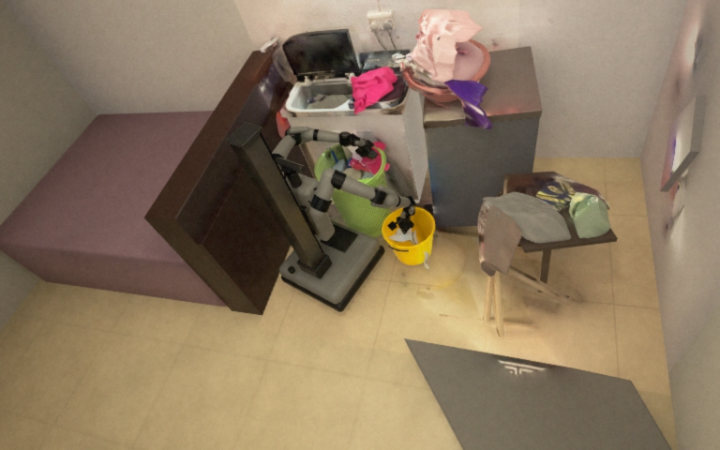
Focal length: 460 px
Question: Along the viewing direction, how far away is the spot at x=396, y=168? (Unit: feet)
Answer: 9.4 ft

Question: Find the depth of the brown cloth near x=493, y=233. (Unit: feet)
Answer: 6.9 ft

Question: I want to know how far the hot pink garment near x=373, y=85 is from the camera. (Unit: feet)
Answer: 8.2 ft

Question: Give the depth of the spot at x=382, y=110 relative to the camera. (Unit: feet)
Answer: 8.2 ft

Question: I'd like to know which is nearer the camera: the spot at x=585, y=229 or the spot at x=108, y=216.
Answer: The spot at x=585, y=229

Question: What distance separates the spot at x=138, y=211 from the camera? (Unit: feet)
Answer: 9.6 ft

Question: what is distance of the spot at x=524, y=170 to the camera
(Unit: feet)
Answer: 8.0 ft

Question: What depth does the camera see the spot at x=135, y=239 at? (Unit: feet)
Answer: 9.1 ft

